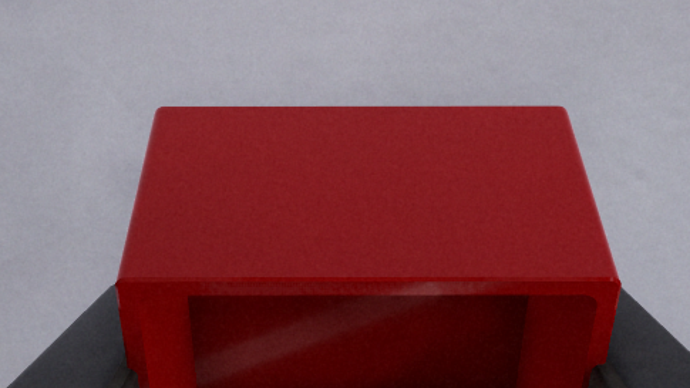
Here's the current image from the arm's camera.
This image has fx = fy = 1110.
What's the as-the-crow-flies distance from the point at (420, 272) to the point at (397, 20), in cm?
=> approximately 6.7 centimeters
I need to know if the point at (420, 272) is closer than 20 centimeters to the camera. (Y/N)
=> Y
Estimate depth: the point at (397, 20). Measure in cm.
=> approximately 13.0 centimeters
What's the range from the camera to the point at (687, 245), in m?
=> approximately 0.158 meters
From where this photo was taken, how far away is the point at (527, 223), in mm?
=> approximately 72 millimeters
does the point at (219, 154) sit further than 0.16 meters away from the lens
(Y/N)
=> N
